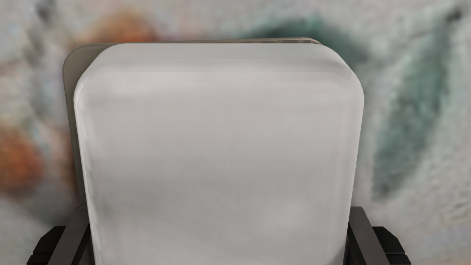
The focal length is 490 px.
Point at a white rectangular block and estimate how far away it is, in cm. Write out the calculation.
Pixel: (231, 199)
Opposite edges: (75, 169), (355, 169)
Apparent size = 355 - 75 = 280 px
Real size: about 5.9 cm
Depth = focal length * real size / apparent size = 490 * 5.9 / 280 = 10.3 cm
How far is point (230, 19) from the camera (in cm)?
11.2
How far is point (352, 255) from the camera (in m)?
0.109
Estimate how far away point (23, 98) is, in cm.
12.0
